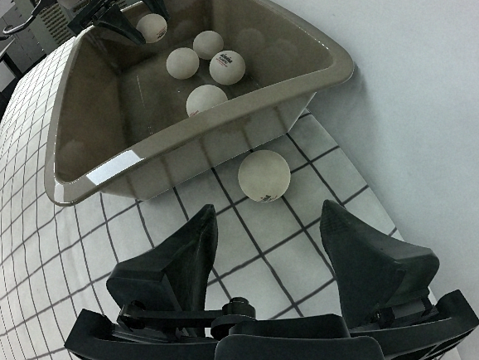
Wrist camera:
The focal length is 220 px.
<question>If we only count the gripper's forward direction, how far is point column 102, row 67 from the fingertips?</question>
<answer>Approx. 173 mm.</answer>
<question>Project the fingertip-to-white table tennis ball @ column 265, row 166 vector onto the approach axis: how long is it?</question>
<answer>Approx. 40 mm.</answer>
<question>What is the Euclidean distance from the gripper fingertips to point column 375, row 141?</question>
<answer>Approx. 109 mm.</answer>
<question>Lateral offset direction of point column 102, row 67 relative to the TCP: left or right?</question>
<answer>Left.</answer>
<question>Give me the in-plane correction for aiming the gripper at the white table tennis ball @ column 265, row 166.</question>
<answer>2 mm left, 14 mm up.</answer>
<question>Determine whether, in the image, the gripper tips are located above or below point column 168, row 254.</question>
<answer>Above.</answer>
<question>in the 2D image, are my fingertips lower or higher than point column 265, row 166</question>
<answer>Lower.</answer>
